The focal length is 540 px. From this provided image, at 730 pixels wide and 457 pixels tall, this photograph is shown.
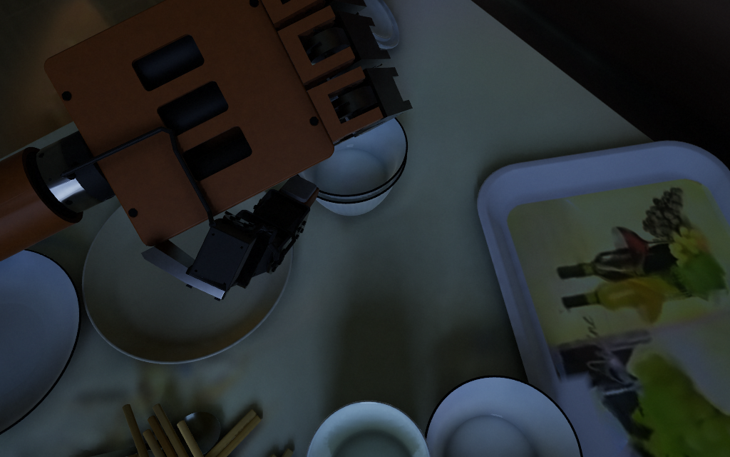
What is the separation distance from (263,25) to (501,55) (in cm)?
42.1

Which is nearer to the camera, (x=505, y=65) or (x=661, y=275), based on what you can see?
(x=661, y=275)

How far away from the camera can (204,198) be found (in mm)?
310

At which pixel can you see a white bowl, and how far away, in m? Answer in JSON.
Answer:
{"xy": [339, 207], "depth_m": 0.511}

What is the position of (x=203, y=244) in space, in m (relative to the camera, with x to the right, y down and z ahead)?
(-0.090, 0.009, 0.303)

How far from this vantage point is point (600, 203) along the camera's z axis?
542 millimetres

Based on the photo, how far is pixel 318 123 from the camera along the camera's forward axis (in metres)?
0.311

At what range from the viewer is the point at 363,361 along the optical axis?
18.77 inches

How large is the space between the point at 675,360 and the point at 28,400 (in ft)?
1.809

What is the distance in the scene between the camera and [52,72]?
0.297 m

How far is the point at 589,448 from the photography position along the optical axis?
1.419 ft

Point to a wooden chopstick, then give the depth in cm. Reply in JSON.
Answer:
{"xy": [135, 428], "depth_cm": 43.4}

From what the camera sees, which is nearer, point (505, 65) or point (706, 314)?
point (706, 314)

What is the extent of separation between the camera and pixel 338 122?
1.007ft

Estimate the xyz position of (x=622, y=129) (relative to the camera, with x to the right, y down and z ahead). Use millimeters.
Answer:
(280, -107, 589)

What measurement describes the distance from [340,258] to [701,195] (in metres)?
0.367

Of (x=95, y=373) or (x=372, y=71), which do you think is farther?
(x=95, y=373)

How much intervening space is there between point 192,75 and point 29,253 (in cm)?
31.8

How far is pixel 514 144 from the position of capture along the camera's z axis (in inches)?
23.01
